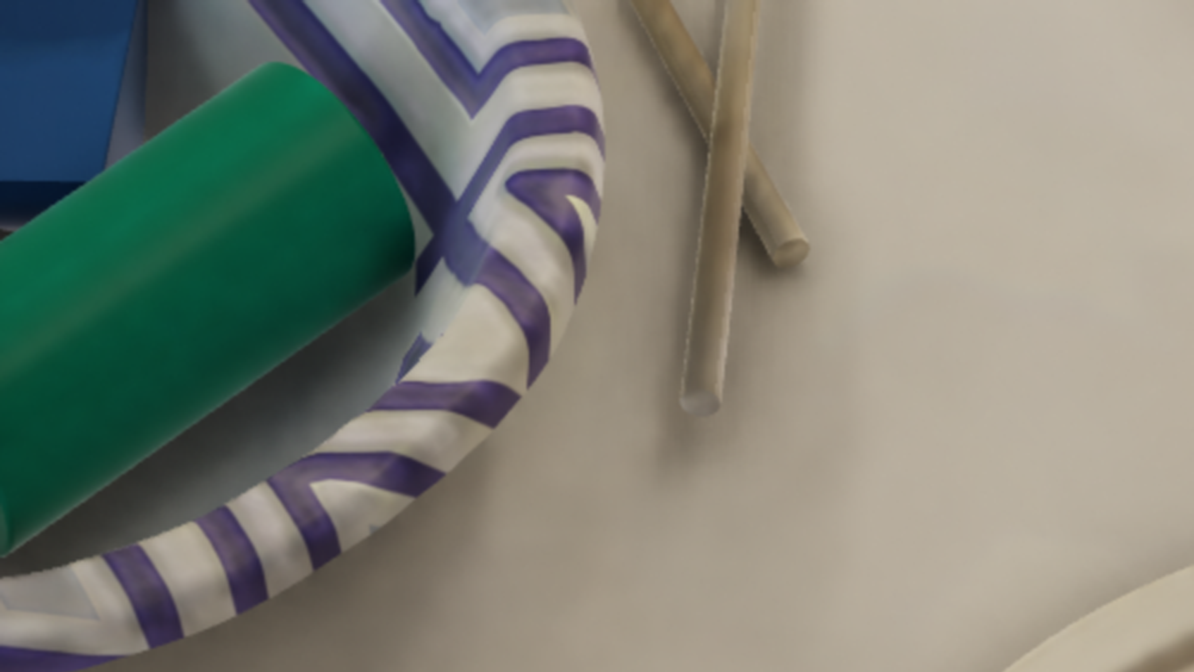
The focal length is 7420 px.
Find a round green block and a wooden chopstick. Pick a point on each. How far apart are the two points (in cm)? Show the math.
Round green block: at (122, 256), depth ≈ 82.3 cm
Wooden chopstick: at (728, 101), depth ≈ 86.9 cm
Difference across the image ≈ 6.9 cm
Depth difference = 86.9 - 82.3 = 4.6 cm
Distance = √(difference across the image² + depth difference²) = √(6.9² + 4.6²) = 8.3 cm
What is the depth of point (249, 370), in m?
0.834
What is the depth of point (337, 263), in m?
0.835
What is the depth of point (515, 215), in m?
0.818
